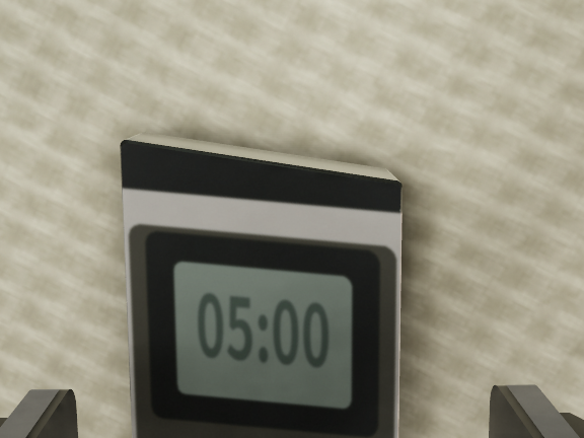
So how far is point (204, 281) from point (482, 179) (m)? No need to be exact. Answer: About 0.06 m
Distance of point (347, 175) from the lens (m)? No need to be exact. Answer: About 0.16 m
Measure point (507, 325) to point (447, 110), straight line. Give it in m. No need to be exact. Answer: About 0.05 m
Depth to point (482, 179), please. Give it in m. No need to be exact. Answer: About 0.19 m
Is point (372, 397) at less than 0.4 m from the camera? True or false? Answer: True
